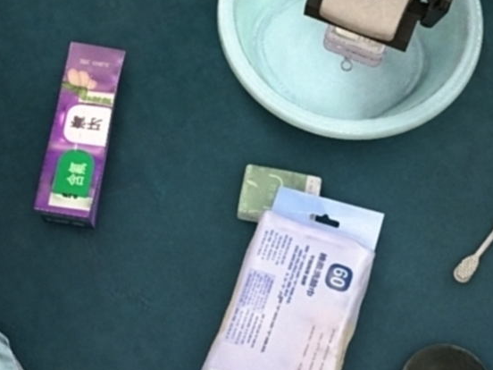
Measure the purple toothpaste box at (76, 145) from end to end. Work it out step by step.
Real size ≈ 18.5 cm
Edge pixels: (62, 224), (94, 45)
Size in the image = √((94 − 62)² + (224 − 45)²) = 182 px
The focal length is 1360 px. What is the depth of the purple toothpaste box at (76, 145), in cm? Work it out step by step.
Distance from the camera = focal length × real size / size in the image = 1360 × 18.5 / 182 = 138.2 cm
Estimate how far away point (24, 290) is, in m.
1.295
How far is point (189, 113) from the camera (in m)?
1.379
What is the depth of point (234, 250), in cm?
132.5
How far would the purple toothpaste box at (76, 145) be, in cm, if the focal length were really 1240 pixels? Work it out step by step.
Distance from the camera = focal length × real size / size in the image = 1240 × 18.5 / 182 = 126.0 cm
